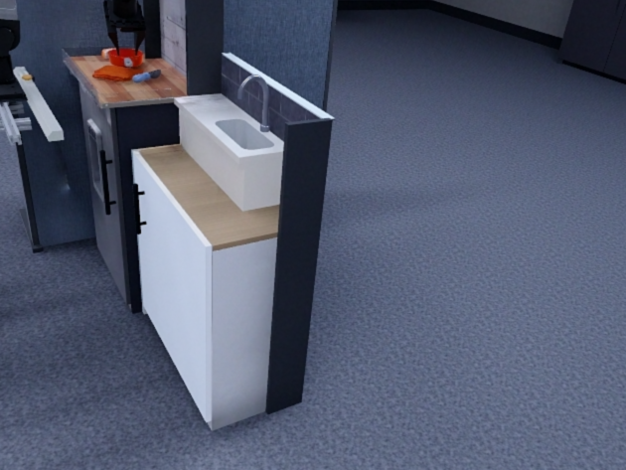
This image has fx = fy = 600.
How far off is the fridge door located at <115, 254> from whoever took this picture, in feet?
5.3 ft
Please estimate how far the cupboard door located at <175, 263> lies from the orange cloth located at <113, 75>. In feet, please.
1.8 ft
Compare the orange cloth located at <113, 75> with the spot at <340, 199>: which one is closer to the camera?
the orange cloth located at <113, 75>
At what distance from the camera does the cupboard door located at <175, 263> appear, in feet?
4.2 ft
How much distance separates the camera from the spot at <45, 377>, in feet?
4.6 ft
